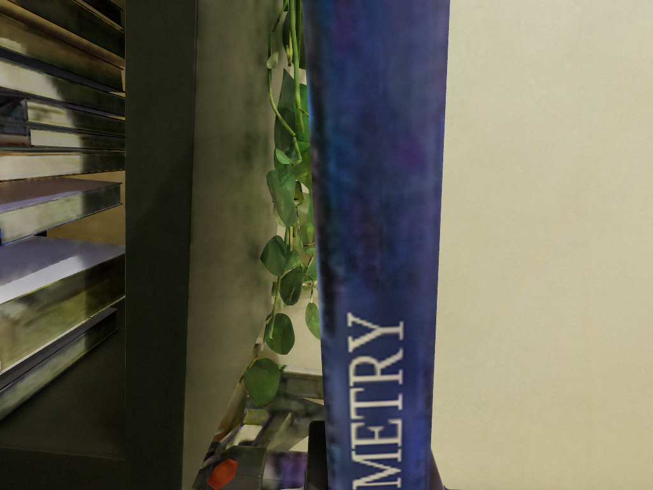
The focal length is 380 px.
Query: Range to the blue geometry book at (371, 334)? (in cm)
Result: Around 9.1 cm.
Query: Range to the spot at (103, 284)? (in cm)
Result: Around 38.3 cm.
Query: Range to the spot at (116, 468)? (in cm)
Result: Around 25.1 cm.
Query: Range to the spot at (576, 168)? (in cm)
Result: Around 60.2 cm.
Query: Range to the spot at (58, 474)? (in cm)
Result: Around 25.2 cm.
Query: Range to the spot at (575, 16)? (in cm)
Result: Around 55.8 cm.
